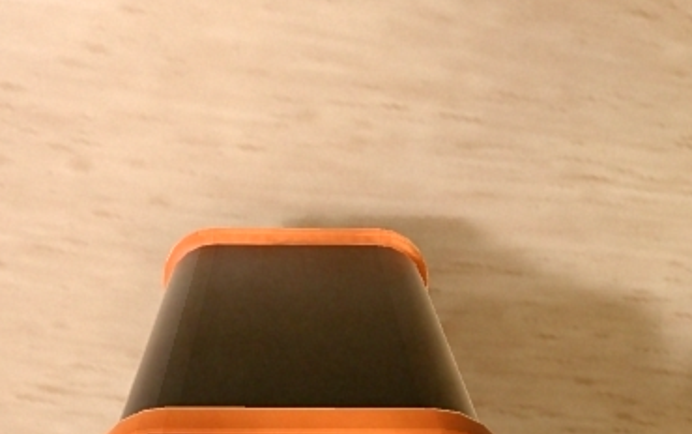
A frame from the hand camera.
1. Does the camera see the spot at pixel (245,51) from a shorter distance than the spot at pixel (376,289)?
No
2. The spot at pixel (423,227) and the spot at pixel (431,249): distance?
Approximately 0.3 inches.
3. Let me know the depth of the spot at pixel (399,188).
Around 9.8 inches.
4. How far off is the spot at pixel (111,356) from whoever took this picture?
Somewhere near 10.1 inches.
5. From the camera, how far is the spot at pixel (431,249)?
Estimated at 10.0 inches.
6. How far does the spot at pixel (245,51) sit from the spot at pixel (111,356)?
Roughly 3.6 inches in a straight line.
